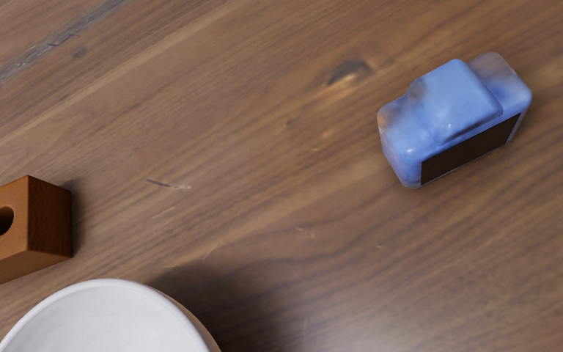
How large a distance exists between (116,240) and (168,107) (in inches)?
4.15

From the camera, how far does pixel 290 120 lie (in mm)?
265

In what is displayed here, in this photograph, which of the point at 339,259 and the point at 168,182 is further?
the point at 168,182

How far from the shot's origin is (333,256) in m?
0.23

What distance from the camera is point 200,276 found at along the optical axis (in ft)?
0.81

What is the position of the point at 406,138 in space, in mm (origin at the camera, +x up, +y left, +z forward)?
(18, -58, 183)

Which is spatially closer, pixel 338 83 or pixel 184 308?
pixel 184 308

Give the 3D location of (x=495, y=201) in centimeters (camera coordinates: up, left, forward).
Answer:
(-1.3, -11.4, 21.0)

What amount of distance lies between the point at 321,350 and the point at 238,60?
8.12 inches

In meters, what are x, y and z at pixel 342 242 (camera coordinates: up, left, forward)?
(-0.038, -0.035, 0.228)

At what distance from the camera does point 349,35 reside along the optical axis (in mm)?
273

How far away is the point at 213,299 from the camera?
24.0 cm

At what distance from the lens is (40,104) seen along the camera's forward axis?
348 millimetres

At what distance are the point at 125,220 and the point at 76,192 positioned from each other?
5.5 cm

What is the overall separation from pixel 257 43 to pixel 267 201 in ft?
0.41

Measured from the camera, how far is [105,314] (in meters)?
0.22

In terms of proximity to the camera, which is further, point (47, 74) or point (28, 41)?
point (28, 41)

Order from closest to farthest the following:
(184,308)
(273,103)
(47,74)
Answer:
(184,308) → (273,103) → (47,74)

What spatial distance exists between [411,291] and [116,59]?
294mm

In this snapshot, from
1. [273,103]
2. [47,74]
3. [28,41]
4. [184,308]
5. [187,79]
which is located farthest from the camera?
[28,41]

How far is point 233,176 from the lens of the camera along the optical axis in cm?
26.4

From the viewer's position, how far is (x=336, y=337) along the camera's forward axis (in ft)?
0.69

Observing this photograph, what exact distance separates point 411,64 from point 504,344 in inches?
6.52
